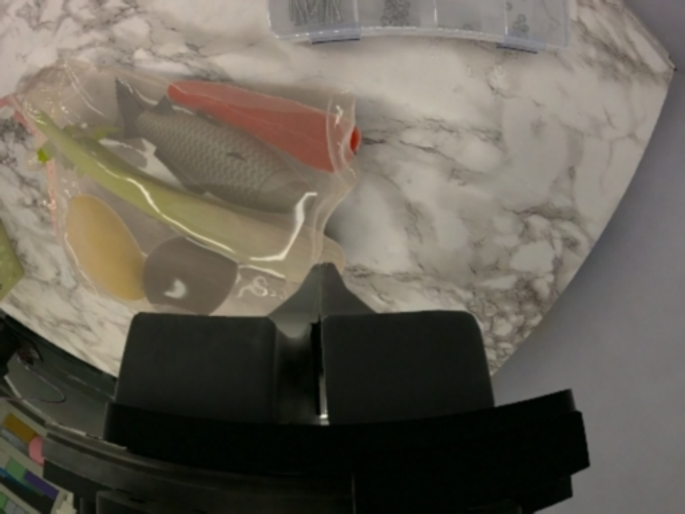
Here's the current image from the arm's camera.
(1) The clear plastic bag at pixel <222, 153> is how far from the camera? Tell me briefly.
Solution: Roughly 0.152 m.
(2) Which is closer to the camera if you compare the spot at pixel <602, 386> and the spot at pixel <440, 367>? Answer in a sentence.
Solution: The spot at pixel <440, 367> sits closer.
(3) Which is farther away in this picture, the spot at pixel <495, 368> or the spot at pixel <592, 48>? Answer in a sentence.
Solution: The spot at pixel <495, 368>, it's more distant.
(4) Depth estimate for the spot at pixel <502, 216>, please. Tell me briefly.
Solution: 0.258 m from the camera.
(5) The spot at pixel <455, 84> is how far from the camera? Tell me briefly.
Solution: Close to 0.203 m.
